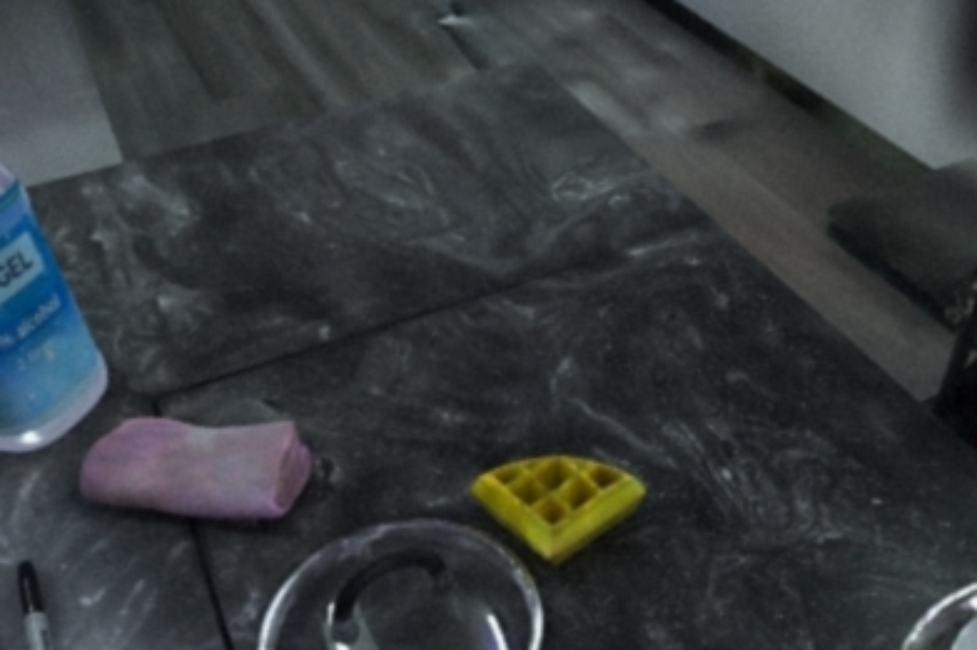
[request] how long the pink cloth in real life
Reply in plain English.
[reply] Probably 15.0 cm.
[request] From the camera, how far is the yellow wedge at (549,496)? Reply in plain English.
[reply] The camera is 66.1 cm from the yellow wedge at (549,496).
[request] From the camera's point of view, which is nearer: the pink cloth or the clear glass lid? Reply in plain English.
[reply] The nearer one is the clear glass lid.
